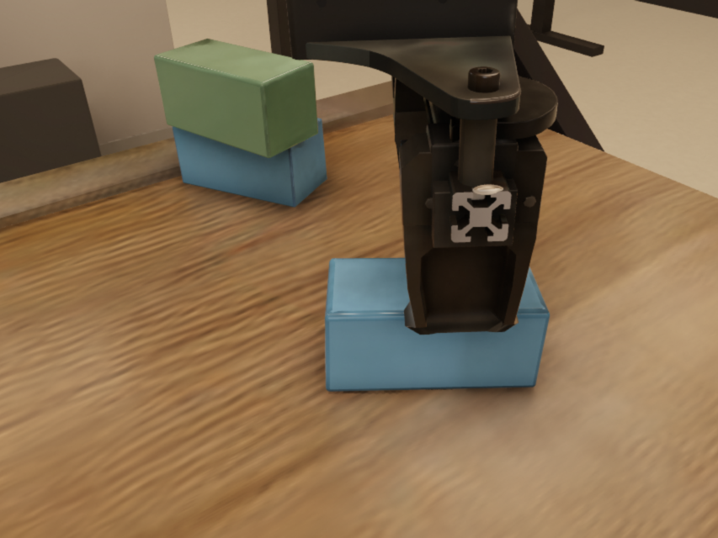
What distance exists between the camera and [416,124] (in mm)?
191

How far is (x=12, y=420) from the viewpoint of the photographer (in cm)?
19.3

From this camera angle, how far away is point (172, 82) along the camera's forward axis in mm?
275

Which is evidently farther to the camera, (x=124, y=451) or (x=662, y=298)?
(x=662, y=298)

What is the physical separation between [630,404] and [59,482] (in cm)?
15.6

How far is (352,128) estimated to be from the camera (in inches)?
14.24

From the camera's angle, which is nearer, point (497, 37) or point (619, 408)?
point (497, 37)

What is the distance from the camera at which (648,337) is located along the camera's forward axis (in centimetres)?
21.5

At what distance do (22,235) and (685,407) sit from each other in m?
0.251

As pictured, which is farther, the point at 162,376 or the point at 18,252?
the point at 18,252

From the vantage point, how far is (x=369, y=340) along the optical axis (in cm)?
18.6

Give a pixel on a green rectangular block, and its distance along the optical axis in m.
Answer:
(273, 92), 0.251 m

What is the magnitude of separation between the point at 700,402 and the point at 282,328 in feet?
0.424

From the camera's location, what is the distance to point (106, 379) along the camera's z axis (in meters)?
0.206

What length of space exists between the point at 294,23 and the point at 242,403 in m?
0.108

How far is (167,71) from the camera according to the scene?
274 millimetres

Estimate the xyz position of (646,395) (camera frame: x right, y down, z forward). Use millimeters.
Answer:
(84, 37, 193)

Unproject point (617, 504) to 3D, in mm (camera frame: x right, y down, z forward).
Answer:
(64, 58, 163)
